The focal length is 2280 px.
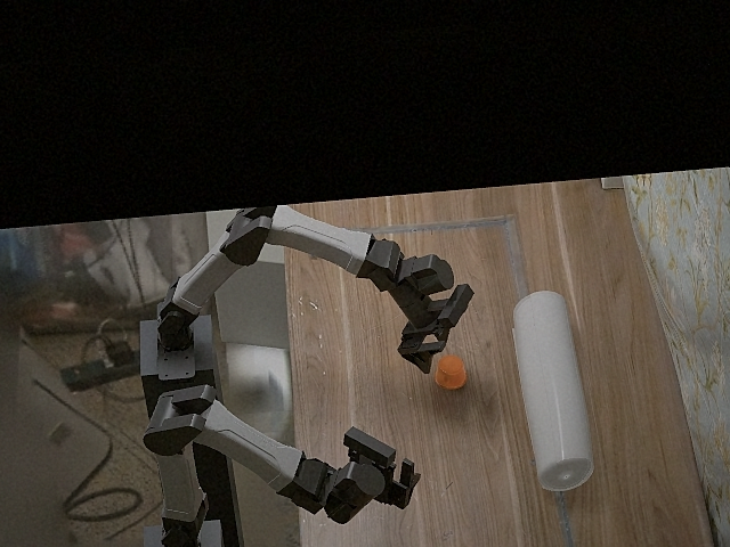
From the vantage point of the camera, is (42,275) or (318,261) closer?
(318,261)

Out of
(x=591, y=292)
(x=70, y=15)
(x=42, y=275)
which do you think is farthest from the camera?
(x=42, y=275)

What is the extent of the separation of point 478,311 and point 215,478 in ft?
2.16

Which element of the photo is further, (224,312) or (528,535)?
(224,312)

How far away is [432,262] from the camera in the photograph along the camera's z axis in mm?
4114

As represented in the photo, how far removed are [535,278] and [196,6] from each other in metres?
1.92

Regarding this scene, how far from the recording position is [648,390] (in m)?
4.31

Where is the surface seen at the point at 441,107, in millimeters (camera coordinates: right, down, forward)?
(86, -186, 2556)

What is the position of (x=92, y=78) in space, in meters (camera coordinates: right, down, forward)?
(-0.312, -0.225, 2.615)

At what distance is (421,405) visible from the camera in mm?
4308

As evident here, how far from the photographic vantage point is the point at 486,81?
8.469ft

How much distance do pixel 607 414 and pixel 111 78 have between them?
1.88 meters

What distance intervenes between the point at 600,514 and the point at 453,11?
166.2cm

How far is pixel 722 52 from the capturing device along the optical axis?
2.60 metres

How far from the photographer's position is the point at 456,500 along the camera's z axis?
4.15 meters

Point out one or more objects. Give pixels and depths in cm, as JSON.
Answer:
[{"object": "white cylinder", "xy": [548, 333], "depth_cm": 427.7}, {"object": "orange cup", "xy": [455, 372], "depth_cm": 430.8}]

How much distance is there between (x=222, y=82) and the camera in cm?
260.0

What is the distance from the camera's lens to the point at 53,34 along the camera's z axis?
105.23 inches
